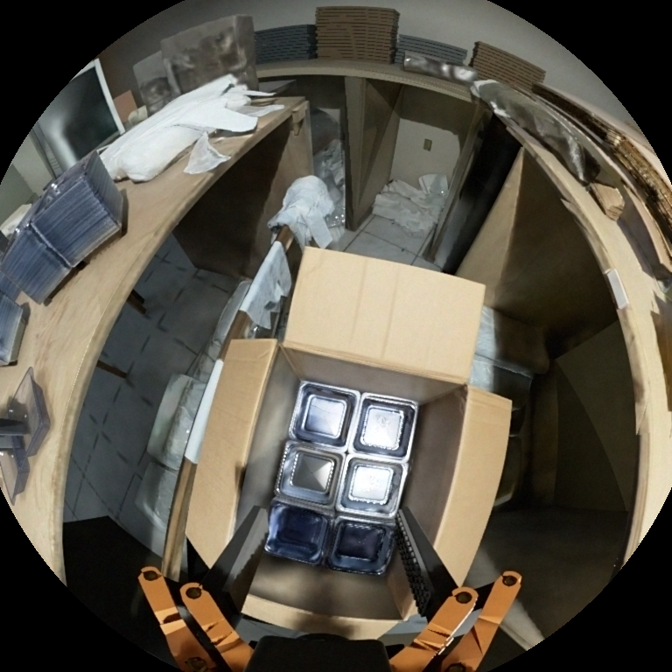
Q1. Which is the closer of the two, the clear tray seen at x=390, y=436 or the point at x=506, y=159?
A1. Pretty sure it's the clear tray seen at x=390, y=436.

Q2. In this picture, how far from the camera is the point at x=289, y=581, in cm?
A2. Estimated at 24.0 centimeters.

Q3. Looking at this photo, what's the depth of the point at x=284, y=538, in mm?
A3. 331 millimeters from the camera.

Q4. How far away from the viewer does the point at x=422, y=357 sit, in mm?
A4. Depth: 281 millimeters.

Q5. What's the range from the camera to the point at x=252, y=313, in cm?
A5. Roughly 57.2 centimeters from the viewpoint.

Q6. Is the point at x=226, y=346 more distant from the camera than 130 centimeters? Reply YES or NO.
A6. NO

